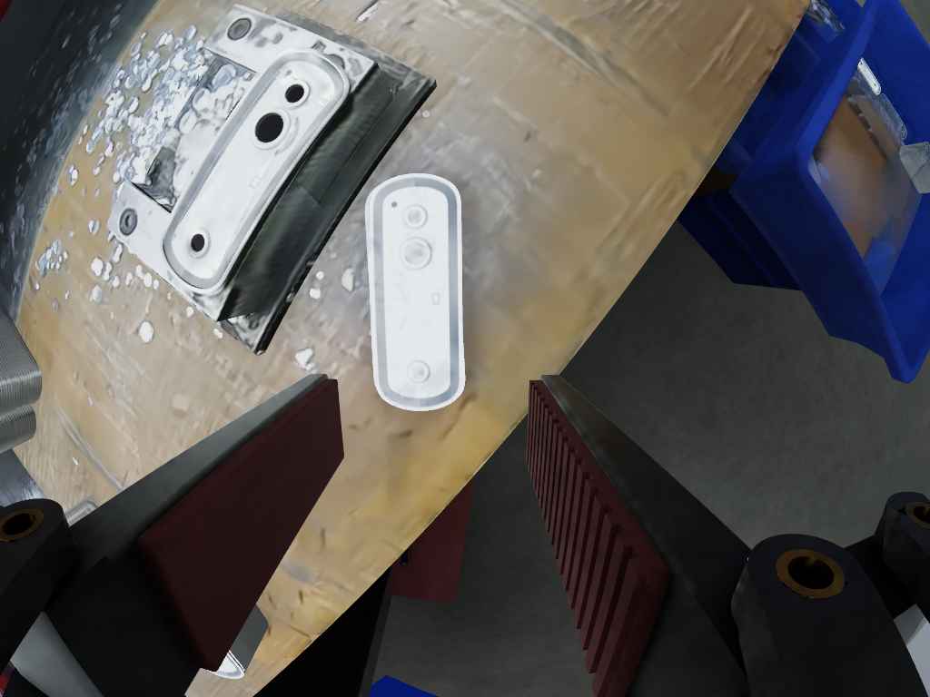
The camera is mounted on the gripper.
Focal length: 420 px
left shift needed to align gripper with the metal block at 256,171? Yes.
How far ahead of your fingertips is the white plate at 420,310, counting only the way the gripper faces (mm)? Roughly 74 mm.
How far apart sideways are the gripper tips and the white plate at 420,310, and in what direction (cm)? 1.0 cm left.
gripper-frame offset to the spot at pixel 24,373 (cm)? 29.4 cm left, 1.3 cm down and 7.1 cm forward.
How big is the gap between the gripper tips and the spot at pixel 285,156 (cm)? Roughly 10.4 cm.
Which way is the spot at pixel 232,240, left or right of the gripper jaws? Left.
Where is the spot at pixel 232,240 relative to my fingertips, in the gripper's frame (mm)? 76 mm left, 50 mm up and 41 mm forward.
